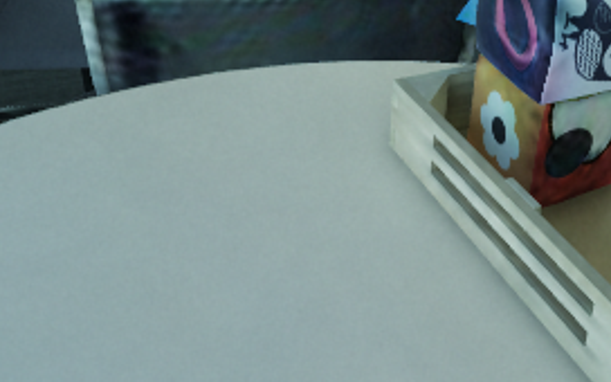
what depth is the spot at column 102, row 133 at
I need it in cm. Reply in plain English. From the look of it, the spot at column 102, row 133 is 63.7 cm from the camera.
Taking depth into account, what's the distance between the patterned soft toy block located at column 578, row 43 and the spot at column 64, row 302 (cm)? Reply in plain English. The vector from the patterned soft toy block located at column 578, row 43 to the spot at column 64, row 302 has a length of 32.7 cm.
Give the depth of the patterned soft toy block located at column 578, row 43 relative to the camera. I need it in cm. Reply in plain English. The photo places the patterned soft toy block located at column 578, row 43 at a depth of 47.5 cm.
